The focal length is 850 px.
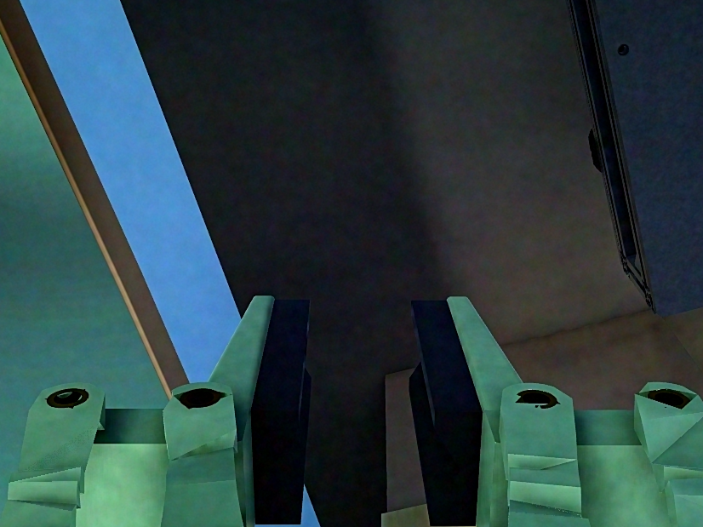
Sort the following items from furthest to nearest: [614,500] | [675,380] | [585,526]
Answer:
[675,380]
[614,500]
[585,526]

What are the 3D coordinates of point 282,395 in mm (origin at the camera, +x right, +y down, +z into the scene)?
(-11, 22, 138)

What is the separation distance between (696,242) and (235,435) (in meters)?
0.77

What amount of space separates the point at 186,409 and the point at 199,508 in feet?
0.08

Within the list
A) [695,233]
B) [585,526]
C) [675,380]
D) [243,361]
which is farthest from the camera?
[675,380]

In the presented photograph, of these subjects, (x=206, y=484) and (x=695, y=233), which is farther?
(x=695, y=233)

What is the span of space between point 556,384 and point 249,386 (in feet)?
3.41

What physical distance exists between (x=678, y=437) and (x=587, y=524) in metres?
0.03

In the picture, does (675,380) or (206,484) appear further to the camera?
(675,380)

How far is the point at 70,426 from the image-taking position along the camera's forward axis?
4.63 inches

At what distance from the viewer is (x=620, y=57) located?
0.75 meters

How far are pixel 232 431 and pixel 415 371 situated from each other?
0.07 meters

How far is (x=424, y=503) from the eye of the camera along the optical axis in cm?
97.5

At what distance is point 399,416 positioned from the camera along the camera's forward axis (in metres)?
1.17

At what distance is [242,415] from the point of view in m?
0.13

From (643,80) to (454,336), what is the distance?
661 millimetres

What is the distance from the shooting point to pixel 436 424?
13.3cm

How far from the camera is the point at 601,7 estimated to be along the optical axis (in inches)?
28.81

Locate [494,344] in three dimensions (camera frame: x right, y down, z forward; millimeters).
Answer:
(26, 15, 155)

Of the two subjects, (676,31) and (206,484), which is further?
(676,31)

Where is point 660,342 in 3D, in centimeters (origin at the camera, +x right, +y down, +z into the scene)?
(41.7, 10.7, 114.6)

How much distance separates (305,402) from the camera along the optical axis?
17.2 centimetres

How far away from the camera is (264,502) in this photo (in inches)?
5.43
